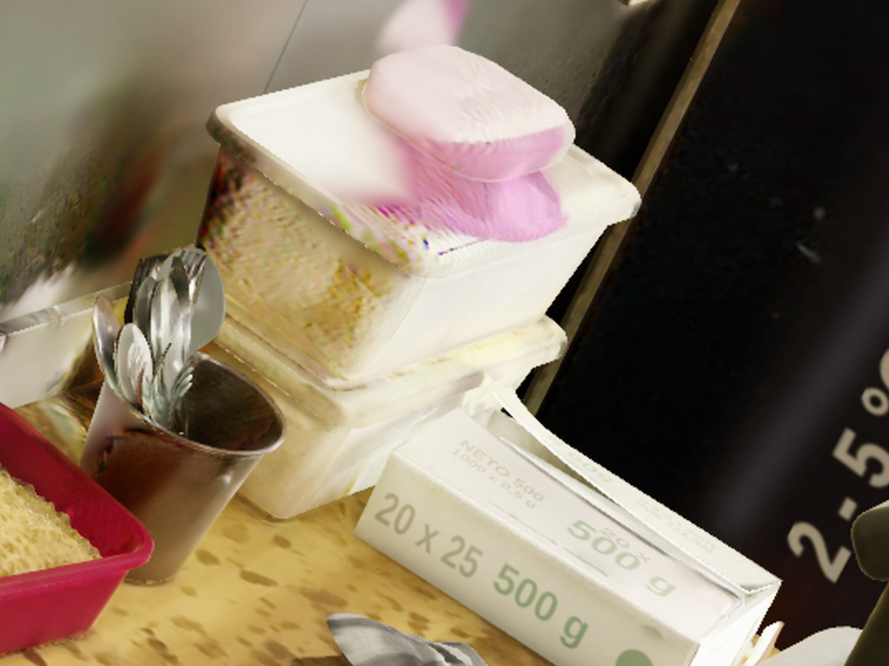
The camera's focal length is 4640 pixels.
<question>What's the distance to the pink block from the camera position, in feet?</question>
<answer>10</answer>
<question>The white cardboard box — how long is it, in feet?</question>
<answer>1</answer>
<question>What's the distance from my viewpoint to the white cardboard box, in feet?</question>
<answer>10</answer>
